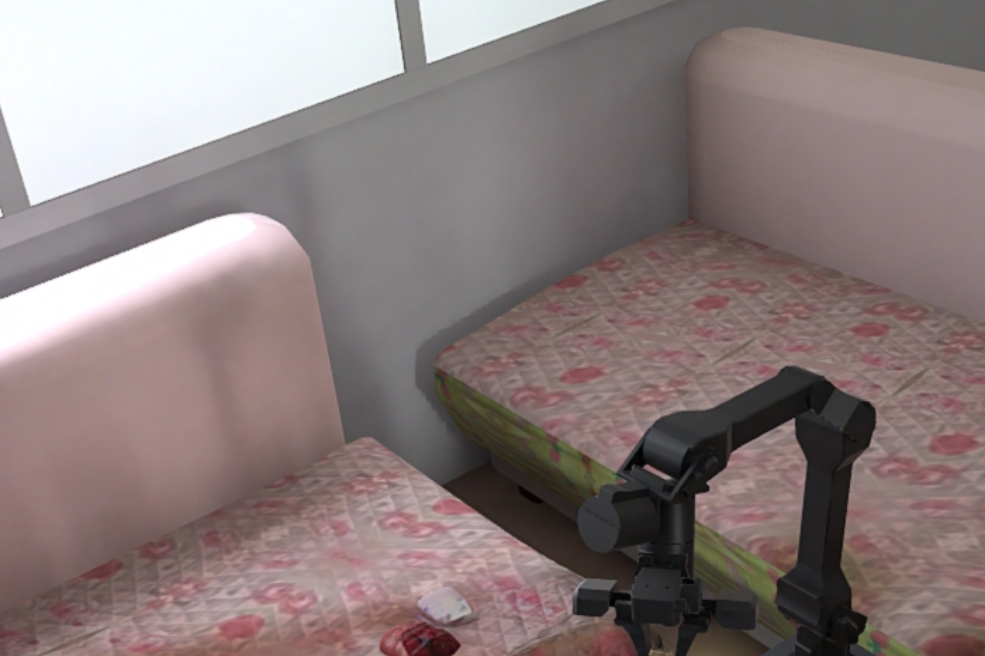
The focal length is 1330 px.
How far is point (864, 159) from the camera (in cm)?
258.5
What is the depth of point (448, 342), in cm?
294.5
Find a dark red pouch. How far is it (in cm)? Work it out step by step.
Position in the image: (422, 649)
Endpoints: (379, 641), (460, 641)
Apparent span = 460 - 379 = 81 px
True span ~ 12.2 cm
Depth = focal length * true span / apparent span = 1330 * 12.2 / 81 = 200.3 cm
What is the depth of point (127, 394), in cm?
222.6
